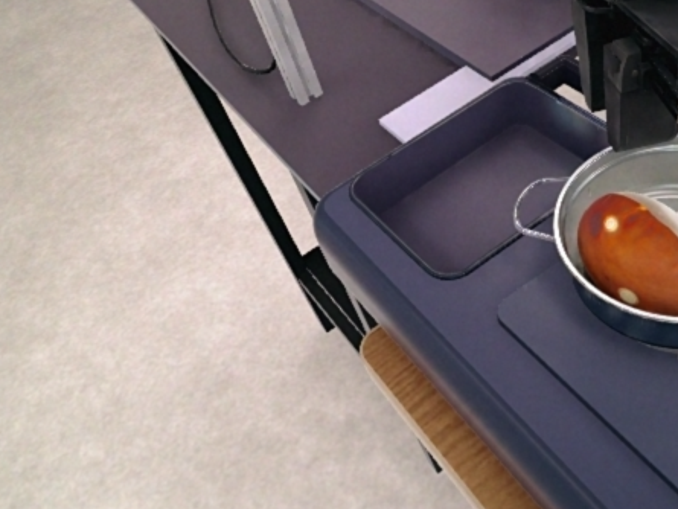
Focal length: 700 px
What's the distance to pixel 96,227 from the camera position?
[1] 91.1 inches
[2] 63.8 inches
2
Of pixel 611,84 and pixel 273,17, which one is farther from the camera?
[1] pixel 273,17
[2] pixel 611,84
1
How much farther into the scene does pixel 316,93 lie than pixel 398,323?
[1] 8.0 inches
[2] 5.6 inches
1
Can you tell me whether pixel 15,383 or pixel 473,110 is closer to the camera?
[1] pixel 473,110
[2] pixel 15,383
1
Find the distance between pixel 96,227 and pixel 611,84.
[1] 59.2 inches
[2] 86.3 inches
1
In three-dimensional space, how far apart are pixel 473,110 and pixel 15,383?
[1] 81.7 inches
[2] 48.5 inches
2
